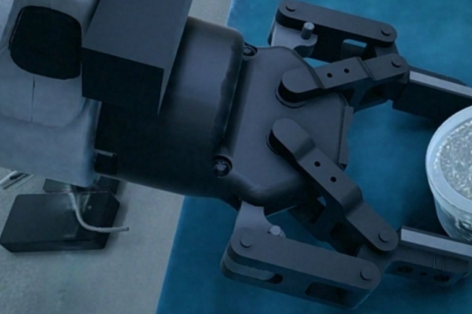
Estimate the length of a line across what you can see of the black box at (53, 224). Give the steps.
Actual size: about 12.1 cm
Edges: (52, 193), (54, 251)
Apparent size = sqrt((54 - 52)^2 + (251 - 193)^2) = 58 px
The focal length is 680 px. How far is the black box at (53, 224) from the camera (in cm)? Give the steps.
Distance from the camera = focal length * actual size / apparent size = 680 * 12.1 / 58 = 141.9 cm
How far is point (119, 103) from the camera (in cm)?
22.3
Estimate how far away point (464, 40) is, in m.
0.374
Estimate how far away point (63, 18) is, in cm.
21.1
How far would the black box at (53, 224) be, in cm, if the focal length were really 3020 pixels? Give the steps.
Distance from the camera = focal length * actual size / apparent size = 3020 * 12.1 / 58 = 630.0 cm
